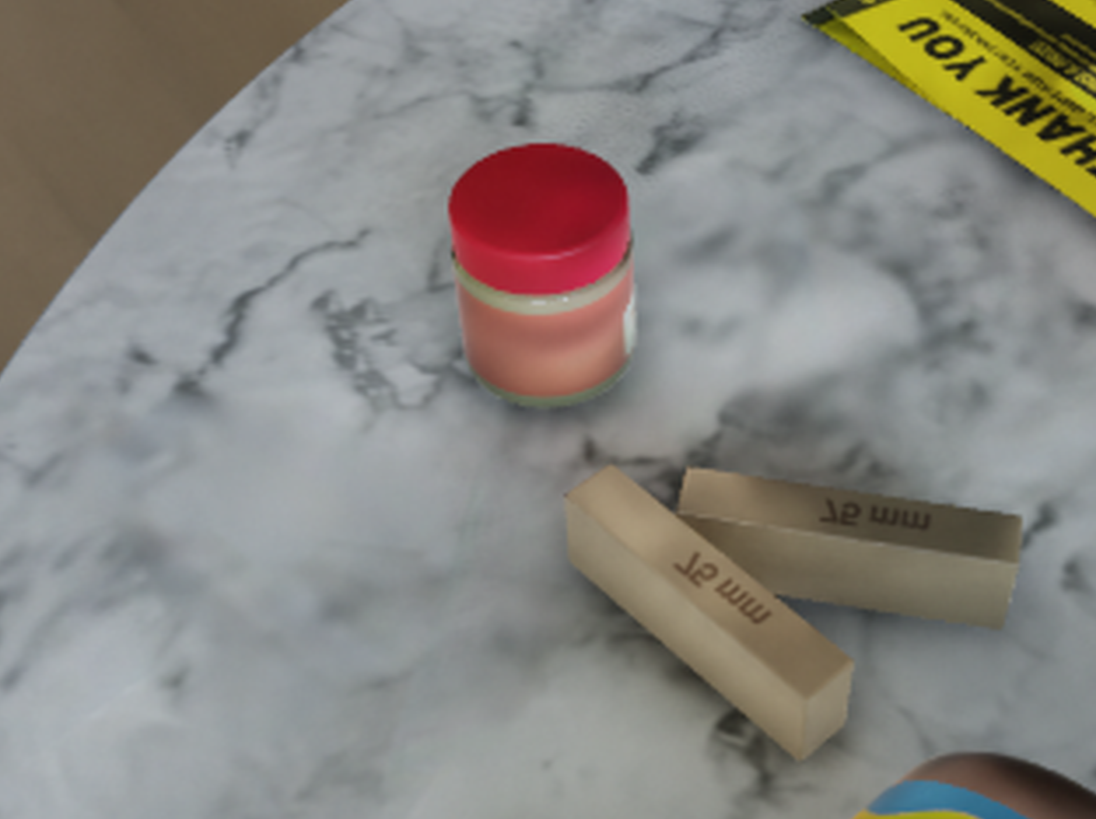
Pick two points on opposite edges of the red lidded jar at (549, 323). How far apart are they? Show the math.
Physical size ≈ 4.3 cm
Opposite edges: (463, 332), (633, 315)
Size in the image = √((633 − 463)² + (332 − 315)²) = 171 px
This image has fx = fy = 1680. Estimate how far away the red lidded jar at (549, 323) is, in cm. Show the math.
Distance from the camera = focal length × physical size / size in the image = 1680 × 4.3 / 171 = 42.2 cm
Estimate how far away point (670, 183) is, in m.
0.49
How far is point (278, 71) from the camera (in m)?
0.54
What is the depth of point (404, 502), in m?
0.41
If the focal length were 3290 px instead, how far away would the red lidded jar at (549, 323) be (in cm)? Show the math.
Distance from the camera = focal length × physical size / size in the image = 3290 × 4.3 / 171 = 82.7 cm
